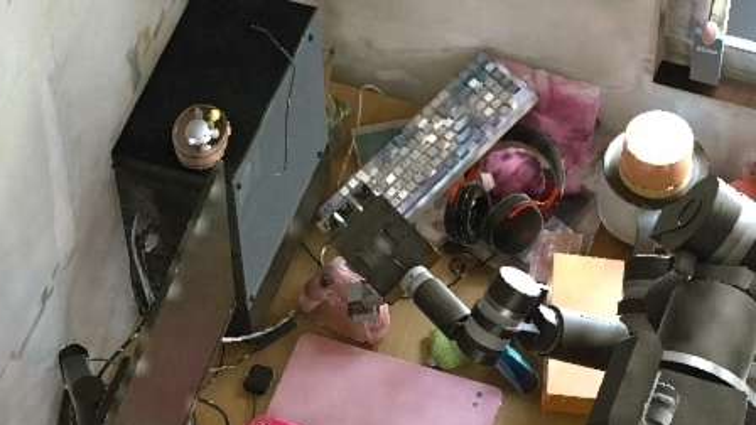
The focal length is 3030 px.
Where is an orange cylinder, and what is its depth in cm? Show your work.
Location: (645, 147)
Edge pixels: (657, 111), (657, 188)
Size in pixels = 188 - 111 = 77 px
Actual size: about 12.3 cm
Depth = focal length * actual size / size in pixels = 3030 * 12.3 / 77 = 484.0 cm
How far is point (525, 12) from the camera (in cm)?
491.7
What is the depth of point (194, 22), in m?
4.680
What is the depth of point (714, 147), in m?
5.026
